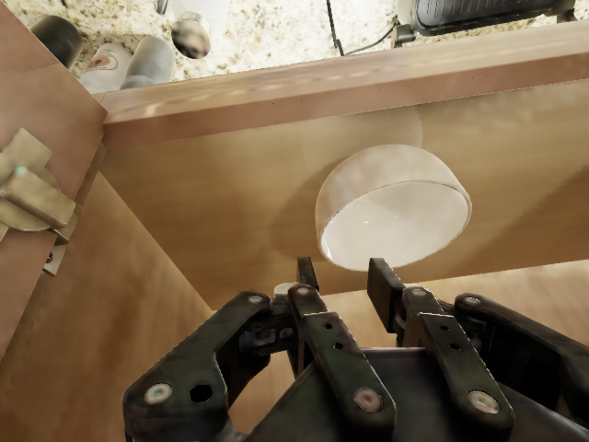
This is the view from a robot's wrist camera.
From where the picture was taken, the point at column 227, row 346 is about 0.093 meters away.
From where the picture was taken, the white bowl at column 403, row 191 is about 0.262 meters away.
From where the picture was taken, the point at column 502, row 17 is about 0.558 meters away.
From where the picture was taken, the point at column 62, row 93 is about 0.170 meters away.
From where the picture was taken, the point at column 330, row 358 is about 0.078 meters away.
